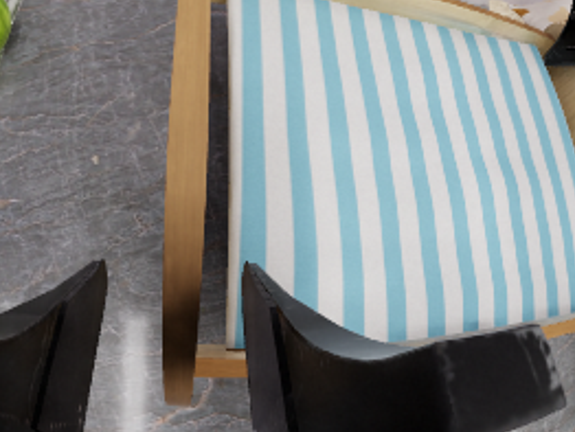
[request] Please estimate how far the wooden pet bed at pixel (365,123) lies from the surface at (95,42).
A) 2 inches B) 13 inches C) 4 inches D) 7 inches
[reply] B) 13 inches
[request] the camera and the wooden pet bed at pixel (365,123) more than 24 inches apart?
A) Yes B) No
[reply] B) No
[request] Which lies at the greater depth: the surface at (253,73) or the surface at (519,38)?
A) the surface at (519,38) B) the surface at (253,73)
[reply] A) the surface at (519,38)
[request] Tell me how far it is between the surface at (433,308) and the surface at (347,194).
A) 7 inches B) 5 inches C) 3 inches
[reply] B) 5 inches
[request] Is the surface at (95,42) nearer to the camera than the surface at (251,132), or the other way round?
A) the surface at (95,42) B) the surface at (251,132)
[reply] B) the surface at (251,132)
[request] what depth is the surface at (34,117) at
A) 25 inches B) 14 inches
[reply] B) 14 inches
[request] How much distance separates the camera from the surface at (433,308)?
A) 6 inches B) 3 inches C) 12 inches
[reply] C) 12 inches
[request] If you measured straight from the surface at (253,73) to the surface at (519,38) with a ruler, what would you get?
A) 15 inches B) 9 inches C) 25 inches
[reply] A) 15 inches
